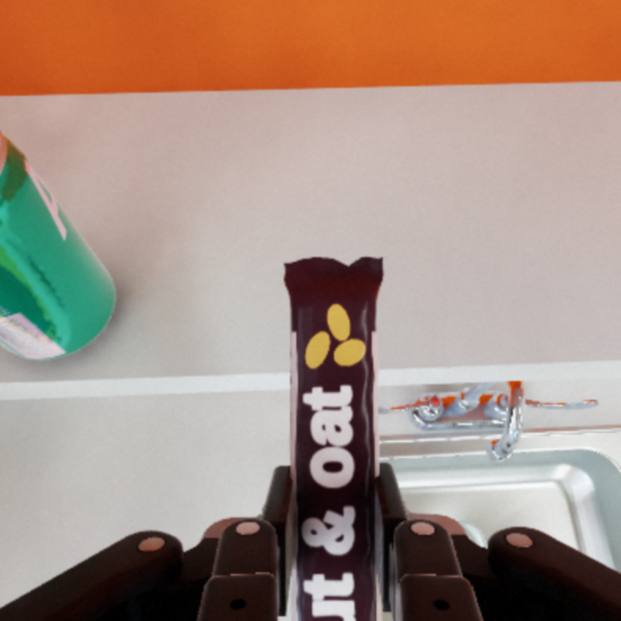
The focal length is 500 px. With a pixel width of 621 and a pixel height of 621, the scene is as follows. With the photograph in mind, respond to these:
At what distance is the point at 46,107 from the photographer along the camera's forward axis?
1.059 feet

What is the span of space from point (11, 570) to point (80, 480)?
12.8 cm

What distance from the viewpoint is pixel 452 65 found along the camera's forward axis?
1.026 feet

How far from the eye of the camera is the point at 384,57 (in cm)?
30.7

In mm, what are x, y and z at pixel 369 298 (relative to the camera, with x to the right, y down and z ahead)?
(16, -3, 139)

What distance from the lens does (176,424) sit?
2.435 ft

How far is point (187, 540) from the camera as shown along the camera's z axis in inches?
26.77

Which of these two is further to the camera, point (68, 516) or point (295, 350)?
point (68, 516)

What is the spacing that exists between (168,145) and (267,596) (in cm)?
28.2

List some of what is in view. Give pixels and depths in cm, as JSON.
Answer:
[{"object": "dark wrapped candy bar", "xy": [333, 436], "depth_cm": 13.6}, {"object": "can", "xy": [19, 239], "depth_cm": 17.5}]

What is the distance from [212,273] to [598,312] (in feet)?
0.65

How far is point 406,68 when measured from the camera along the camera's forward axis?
31.4 centimetres

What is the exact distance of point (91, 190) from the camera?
290 mm

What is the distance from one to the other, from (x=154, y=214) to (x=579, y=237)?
236 millimetres

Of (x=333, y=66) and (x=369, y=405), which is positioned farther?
(x=333, y=66)

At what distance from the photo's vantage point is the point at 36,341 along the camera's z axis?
0.22 m

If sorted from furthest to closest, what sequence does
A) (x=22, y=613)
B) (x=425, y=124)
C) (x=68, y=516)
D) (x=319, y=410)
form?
(x=68, y=516), (x=425, y=124), (x=319, y=410), (x=22, y=613)

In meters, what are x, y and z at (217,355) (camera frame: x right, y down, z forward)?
(-0.045, 0.021, 0.242)
